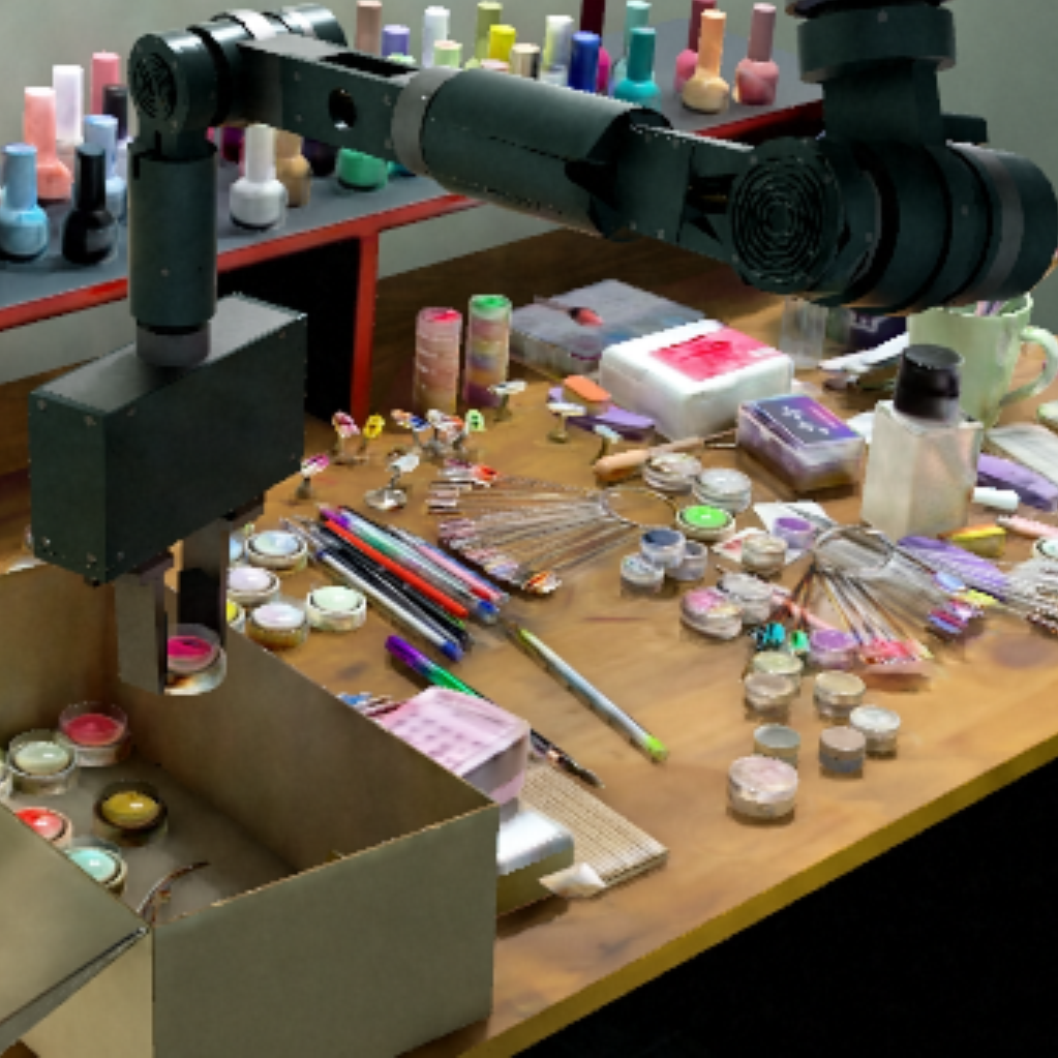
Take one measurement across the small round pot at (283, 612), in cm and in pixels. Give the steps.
Actual span ≈ 3.5 cm
Edges: (248, 612), (307, 612)
Apparent span = 307 - 248 = 59 px
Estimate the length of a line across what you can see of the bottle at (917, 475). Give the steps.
Actual span ≈ 7.1 cm
Edges: (865, 469), (974, 483)
Apparent span = √((974 - 865)² + (483 - 469)²) = 110 px
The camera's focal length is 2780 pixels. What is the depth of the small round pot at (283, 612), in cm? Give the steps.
Distance = focal length · actual span / apparent span = 2780 · 3.5 / 59 = 164.9 cm
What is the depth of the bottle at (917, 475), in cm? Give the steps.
Distance = focal length · actual span / apparent span = 2780 · 7.1 / 110 = 179.4 cm
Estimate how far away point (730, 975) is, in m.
2.56
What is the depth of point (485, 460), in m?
1.89
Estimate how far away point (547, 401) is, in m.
1.97
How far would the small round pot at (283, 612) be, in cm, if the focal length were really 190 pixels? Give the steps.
Distance = focal length · actual span / apparent span = 190 · 3.5 / 59 = 11.3 cm
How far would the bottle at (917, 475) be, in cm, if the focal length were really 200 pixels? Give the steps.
Distance = focal length · actual span / apparent span = 200 · 7.1 / 110 = 12.9 cm
